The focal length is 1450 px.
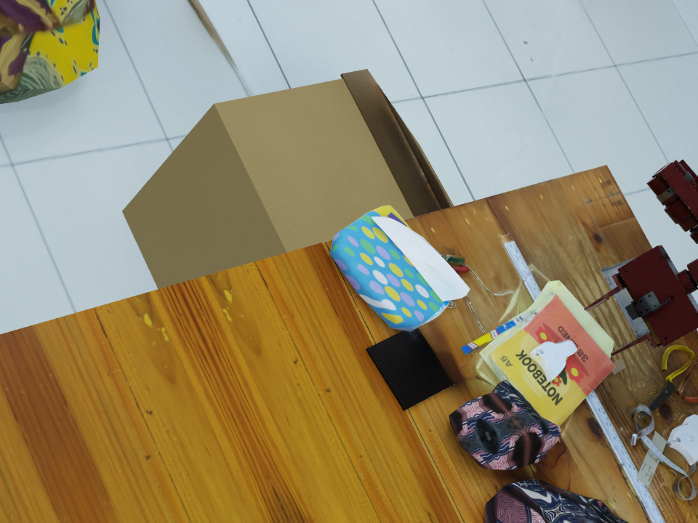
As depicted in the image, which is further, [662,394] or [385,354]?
[662,394]

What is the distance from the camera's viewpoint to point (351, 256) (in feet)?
7.275

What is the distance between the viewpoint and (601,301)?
7.601ft

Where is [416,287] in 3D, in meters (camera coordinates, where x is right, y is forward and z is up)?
(0.106, 2.259, -0.040)

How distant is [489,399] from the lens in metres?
2.220

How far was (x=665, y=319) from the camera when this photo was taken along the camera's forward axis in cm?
227.1

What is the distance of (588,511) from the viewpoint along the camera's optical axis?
7.313 feet

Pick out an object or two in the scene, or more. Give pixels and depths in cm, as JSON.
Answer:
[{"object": "patterned cloth", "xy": [517, 441], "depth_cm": 219.2}, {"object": "black mat", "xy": [411, 373], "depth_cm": 221.6}, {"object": "polka dot pouch", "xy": [393, 285], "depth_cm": 223.6}, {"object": "long ruler", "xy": [611, 437], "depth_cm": 237.7}]

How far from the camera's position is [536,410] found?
90.91 inches

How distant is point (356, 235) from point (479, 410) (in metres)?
0.327

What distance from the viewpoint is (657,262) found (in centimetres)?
227.2

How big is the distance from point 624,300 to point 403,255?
481 millimetres

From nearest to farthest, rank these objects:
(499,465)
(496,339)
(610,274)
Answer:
(499,465) → (496,339) → (610,274)

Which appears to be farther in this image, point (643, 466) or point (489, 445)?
point (643, 466)

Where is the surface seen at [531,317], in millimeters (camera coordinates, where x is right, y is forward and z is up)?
(299, 2390, -93)

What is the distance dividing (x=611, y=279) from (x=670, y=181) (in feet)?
0.663

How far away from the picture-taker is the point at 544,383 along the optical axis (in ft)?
7.682

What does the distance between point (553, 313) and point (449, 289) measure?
0.751 feet
